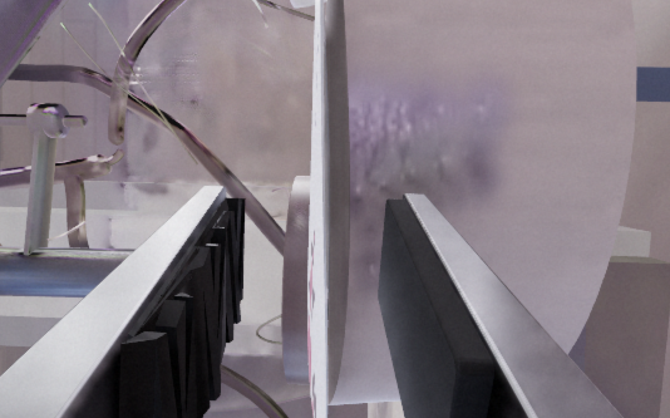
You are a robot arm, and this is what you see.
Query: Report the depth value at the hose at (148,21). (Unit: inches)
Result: 24.8
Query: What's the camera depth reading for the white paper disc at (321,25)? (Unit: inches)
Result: 3.1
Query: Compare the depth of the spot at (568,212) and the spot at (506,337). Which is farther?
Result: spot at (568,212)
